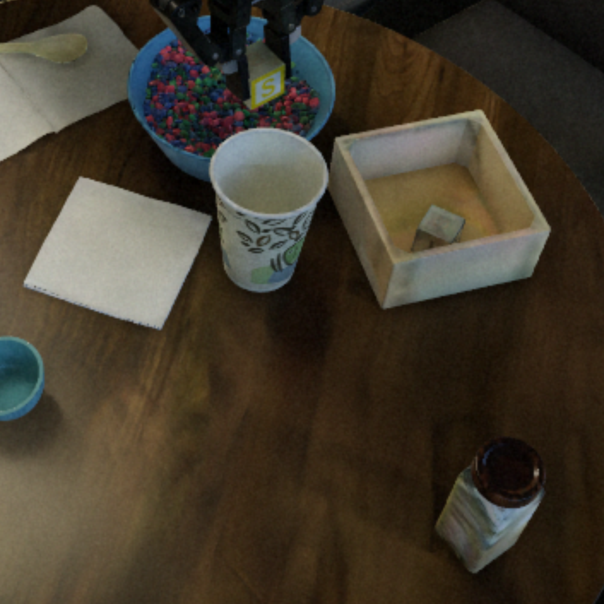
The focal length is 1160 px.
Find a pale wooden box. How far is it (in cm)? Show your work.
Position in the image: (505, 219)
Edges: (345, 226), (526, 186)
Apparent span = sqrt((526 - 345)^2 + (226 - 186)^2) = 185 px
Actual span: about 14.6 cm
Depth = focal length * actual span / apparent span = 1160 * 14.6 / 185 = 91.5 cm
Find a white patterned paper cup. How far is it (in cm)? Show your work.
Position in the image: (252, 171)
Edges: (261, 128), (286, 282)
Apparent span = sqrt((286 - 261)^2 + (282 - 128)^2) = 156 px
Actual span: about 12.7 cm
Depth = focal length * actual span / apparent span = 1160 * 12.7 / 156 = 94.4 cm
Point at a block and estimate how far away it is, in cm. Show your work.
Position in the image: (264, 82)
Edges: (263, 102), (265, 46)
Apparent span = sqrt((265 - 263)^2 + (102 - 46)^2) = 56 px
Actual span: about 3.8 cm
Depth = focal length * actual span / apparent span = 1160 * 3.8 / 56 = 78.7 cm
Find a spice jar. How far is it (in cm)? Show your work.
Position in the image: (467, 524)
Edges: (446, 499), (518, 535)
Apparent span = sqrt((518 - 446)^2 + (535 - 499)^2) = 80 px
Actual span: about 5.6 cm
Depth = focal length * actual span / apparent span = 1160 * 5.6 / 80 = 81.2 cm
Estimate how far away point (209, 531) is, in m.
0.809
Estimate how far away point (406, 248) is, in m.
0.948
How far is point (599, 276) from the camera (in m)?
0.942
